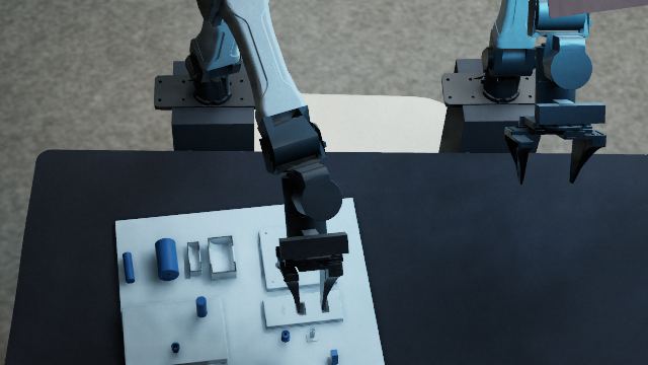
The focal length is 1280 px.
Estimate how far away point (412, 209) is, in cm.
208.1
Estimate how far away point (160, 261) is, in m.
1.964
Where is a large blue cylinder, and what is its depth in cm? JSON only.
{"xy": [167, 258], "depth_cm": 196.4}
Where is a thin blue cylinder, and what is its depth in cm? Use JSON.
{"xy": [128, 265], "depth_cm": 197.5}
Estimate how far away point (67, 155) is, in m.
2.115
